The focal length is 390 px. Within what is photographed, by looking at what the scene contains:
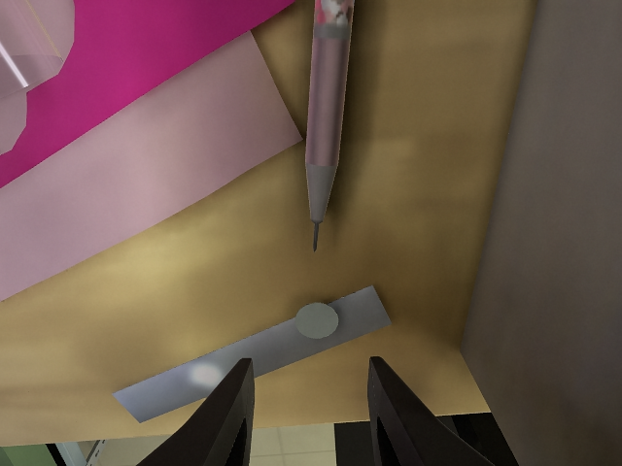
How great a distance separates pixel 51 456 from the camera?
101.6 centimetres

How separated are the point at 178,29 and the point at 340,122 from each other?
0.050 meters

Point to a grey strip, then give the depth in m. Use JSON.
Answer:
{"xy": [276, 347], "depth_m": 0.149}

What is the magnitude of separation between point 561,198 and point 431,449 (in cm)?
6.7

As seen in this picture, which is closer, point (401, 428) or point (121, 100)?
point (401, 428)

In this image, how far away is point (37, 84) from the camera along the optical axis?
0.360ft

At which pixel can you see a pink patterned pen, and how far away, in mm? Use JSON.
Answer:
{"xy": [330, 45], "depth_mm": 98}

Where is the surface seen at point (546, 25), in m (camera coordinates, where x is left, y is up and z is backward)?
(-0.061, 0.053, -0.100)

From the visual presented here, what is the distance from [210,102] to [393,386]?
0.296 ft

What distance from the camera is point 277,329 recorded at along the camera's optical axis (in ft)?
0.478

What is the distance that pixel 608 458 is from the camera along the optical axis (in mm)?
78

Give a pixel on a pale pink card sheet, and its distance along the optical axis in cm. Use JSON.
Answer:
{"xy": [63, 227], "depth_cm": 12.8}

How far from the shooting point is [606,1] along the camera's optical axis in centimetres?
8.0

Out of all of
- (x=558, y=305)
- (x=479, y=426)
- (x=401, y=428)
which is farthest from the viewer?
(x=479, y=426)

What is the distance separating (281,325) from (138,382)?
0.065 metres

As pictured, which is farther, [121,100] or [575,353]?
[121,100]

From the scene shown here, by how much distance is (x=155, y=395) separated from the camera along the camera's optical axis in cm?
15.9

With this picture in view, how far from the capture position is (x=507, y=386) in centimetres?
11.6

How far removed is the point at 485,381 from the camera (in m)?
0.131

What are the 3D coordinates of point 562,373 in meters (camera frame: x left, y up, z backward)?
(-0.060, -0.033, -0.092)
